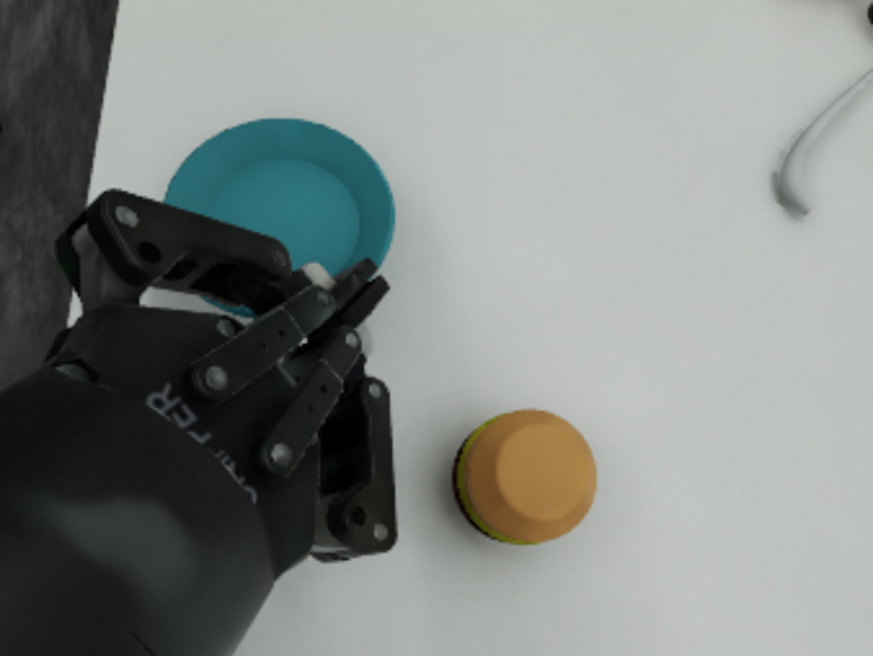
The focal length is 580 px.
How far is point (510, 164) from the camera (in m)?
0.305
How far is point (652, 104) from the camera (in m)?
0.325
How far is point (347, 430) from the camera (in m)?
0.207
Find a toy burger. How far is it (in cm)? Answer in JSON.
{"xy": [510, 481], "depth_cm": 20.4}
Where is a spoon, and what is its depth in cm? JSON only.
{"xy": [796, 192], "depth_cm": 31.0}
